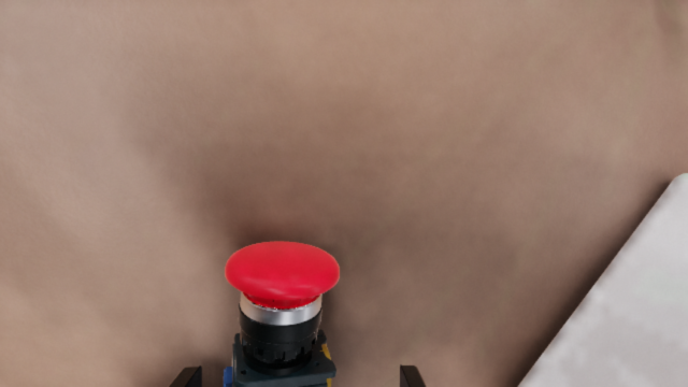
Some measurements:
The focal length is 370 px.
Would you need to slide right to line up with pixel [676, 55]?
Yes
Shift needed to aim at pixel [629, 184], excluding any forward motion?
Right: 179 millimetres, up: 79 millimetres
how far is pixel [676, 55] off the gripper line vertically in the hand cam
Up: 150 millimetres
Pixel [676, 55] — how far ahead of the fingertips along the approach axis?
Roughly 48 millimetres
